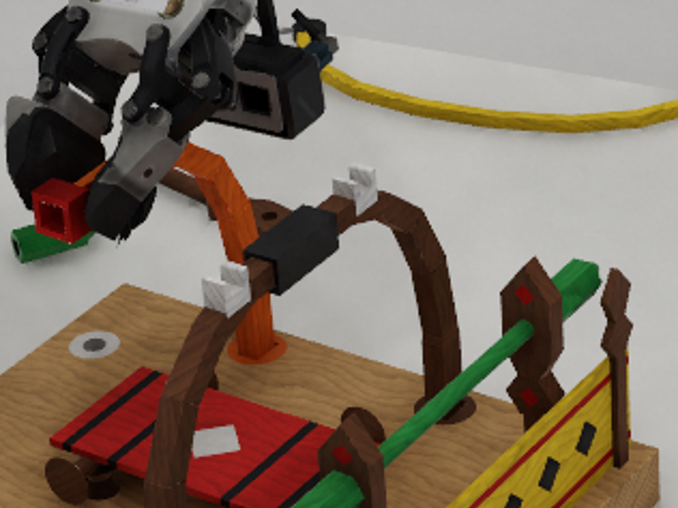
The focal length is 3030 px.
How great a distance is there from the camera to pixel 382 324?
1.474m

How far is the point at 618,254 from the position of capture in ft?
4.974

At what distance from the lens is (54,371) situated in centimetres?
140.3

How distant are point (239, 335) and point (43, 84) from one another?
0.620ft

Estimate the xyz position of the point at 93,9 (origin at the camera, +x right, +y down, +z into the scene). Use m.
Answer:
(-0.104, -0.103, 1.274)

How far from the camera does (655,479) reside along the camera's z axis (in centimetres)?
132.0

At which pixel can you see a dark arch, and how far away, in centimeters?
(432, 279), 130.6 centimeters

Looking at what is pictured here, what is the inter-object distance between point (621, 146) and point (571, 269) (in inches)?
13.78

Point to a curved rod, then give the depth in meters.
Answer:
[666, 112], 1.630 meters

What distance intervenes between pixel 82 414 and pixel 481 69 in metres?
0.457

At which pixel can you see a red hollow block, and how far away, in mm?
[52, 206], 1262 mm

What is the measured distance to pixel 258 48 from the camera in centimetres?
135.6

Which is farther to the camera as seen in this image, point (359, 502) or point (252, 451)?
point (252, 451)

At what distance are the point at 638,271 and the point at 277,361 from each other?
208mm

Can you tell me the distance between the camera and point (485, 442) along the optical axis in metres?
1.329

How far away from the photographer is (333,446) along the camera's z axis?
3.775ft

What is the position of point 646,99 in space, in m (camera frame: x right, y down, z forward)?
(0.169, -0.085, 1.656)

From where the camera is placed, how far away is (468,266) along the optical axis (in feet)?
4.972

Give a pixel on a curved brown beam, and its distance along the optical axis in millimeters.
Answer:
[161,479], 1174 millimeters
